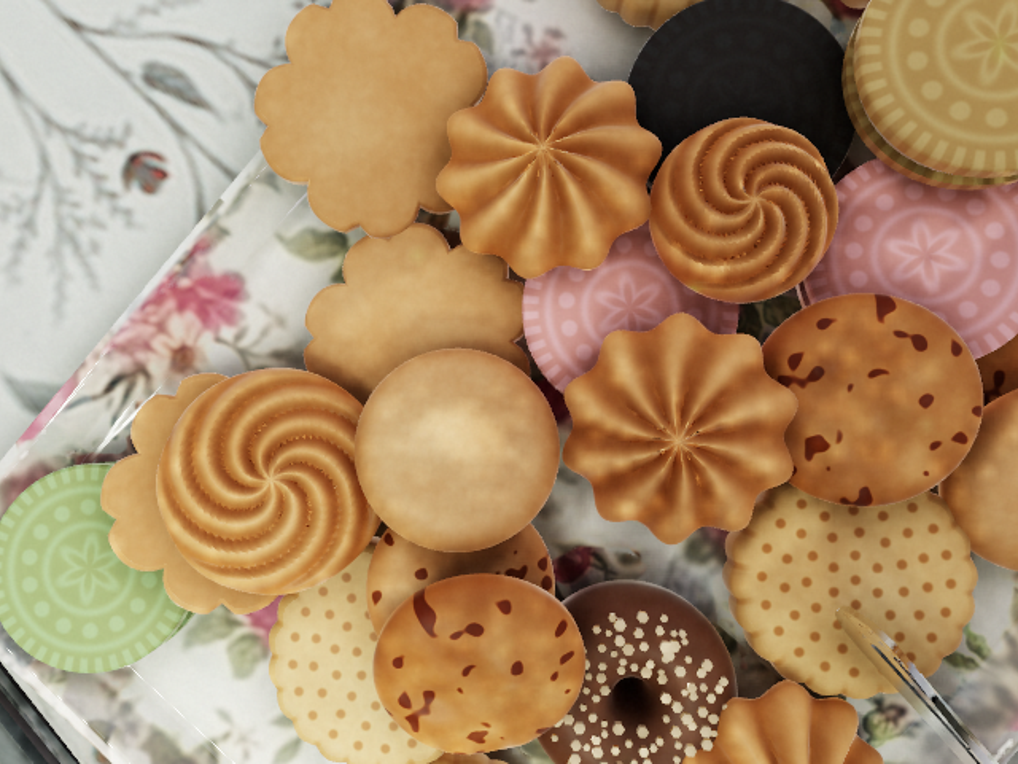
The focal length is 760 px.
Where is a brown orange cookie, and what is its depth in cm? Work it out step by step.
Position in the image: (471, 643)
Endpoints: (373, 683), (583, 641)
Span in pixels = √((583 - 373)² + (683 - 641)²) = 214 px
Physical span ≈ 4.2 cm
Depth = focal length × physical span / span in pixels = 760 × 4.2 / 214 = 14.9 cm
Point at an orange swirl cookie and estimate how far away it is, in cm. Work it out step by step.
Position in the image: (705, 198)
Endpoints: (658, 253), (826, 169)
Span in pixels = √((826 - 658)² + (253 - 169)²) = 188 px
Physical span ≈ 3.6 cm
Depth = focal length × physical span / span in pixels = 760 × 3.6 / 188 = 14.6 cm
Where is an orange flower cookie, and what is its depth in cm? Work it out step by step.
Position in the image: (594, 166)
Endpoints: (467, 249), (631, 86)
Span in pixels = √((631 - 467)² + (249 - 86)²) = 231 px
Physical span ≈ 4.7 cm
Depth = focal length × physical span / span in pixels = 760 × 4.7 / 231 = 15.5 cm
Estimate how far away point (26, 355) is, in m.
0.188
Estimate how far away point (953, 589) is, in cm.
15.9
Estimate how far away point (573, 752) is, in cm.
15.7
